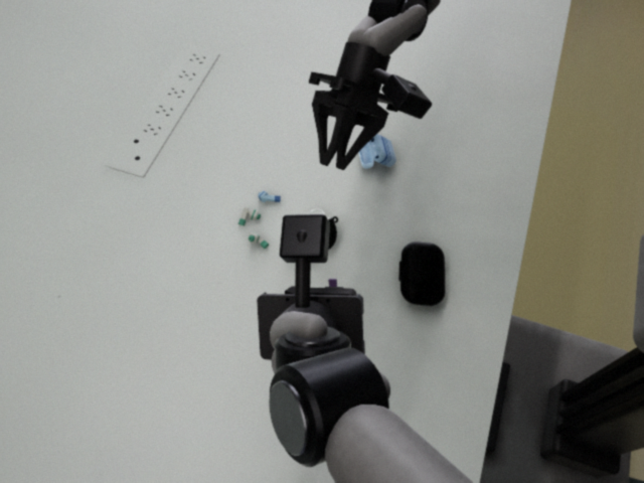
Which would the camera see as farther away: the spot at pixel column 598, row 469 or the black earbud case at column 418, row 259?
The spot at pixel column 598, row 469 is further away.

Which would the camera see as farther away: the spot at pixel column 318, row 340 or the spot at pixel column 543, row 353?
The spot at pixel column 543, row 353 is further away.

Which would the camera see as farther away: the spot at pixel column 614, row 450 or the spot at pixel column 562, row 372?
The spot at pixel column 562, row 372 is further away.

